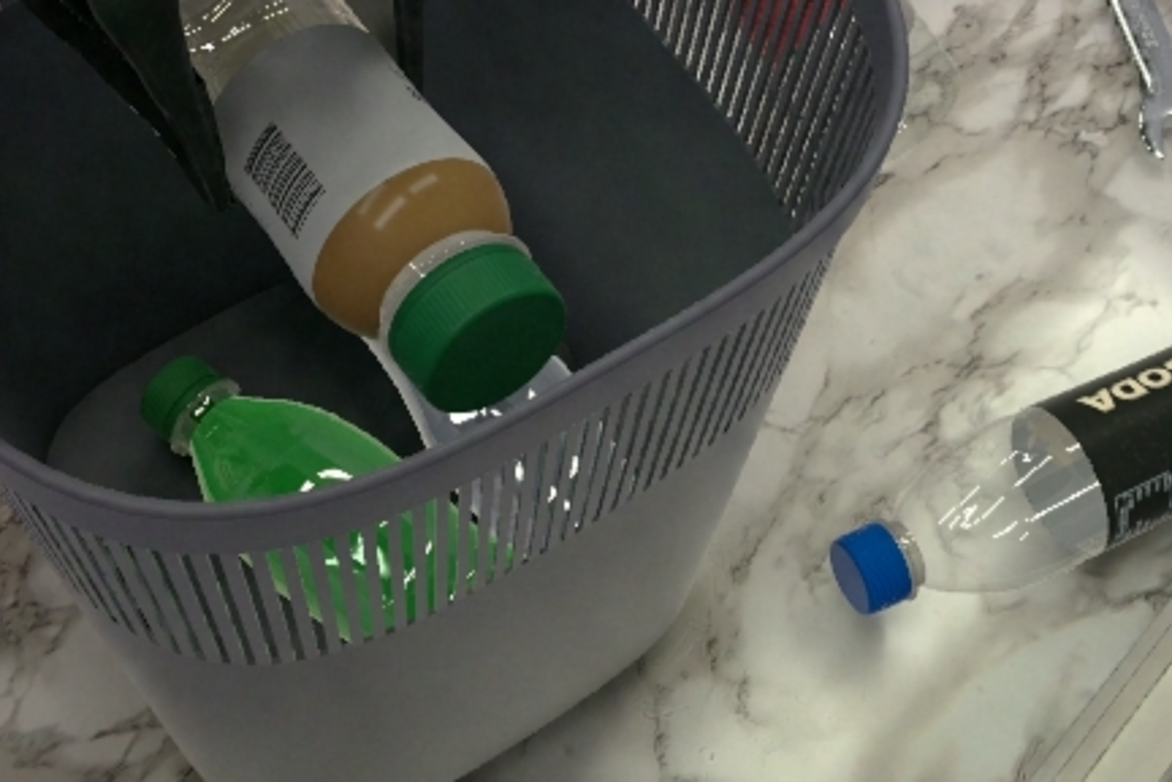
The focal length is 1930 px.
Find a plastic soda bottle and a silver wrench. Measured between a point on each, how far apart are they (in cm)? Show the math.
Plastic soda bottle: at (1010, 487), depth ≈ 67.5 cm
Silver wrench: at (1159, 61), depth ≈ 84.0 cm
Offset across the image ≈ 20.0 cm
Depth offset = 84.0 - 67.5 = 16.5 cm
Total distance = √(offset across the image² + depth offset²) = √(20.0² + 16.5²) = 25.9 cm
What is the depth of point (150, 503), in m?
0.379
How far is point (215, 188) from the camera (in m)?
0.479
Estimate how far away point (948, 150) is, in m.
0.815
